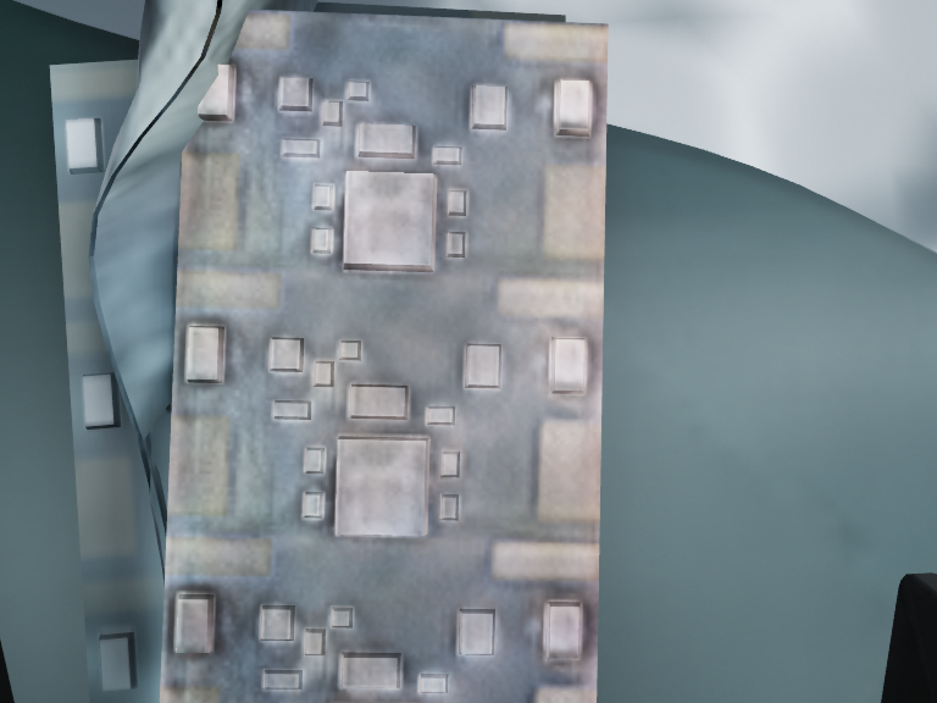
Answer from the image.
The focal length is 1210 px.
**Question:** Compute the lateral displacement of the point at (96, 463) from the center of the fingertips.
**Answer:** left 0.031 meters

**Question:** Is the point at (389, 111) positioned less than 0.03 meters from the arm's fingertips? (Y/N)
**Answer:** N

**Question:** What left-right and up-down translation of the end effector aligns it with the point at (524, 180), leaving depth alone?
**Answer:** right 0.006 meters; up 0.028 meters

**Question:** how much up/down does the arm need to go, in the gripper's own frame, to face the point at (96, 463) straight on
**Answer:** up 0.006 meters

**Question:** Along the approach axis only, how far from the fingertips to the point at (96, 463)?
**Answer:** 0.018 meters

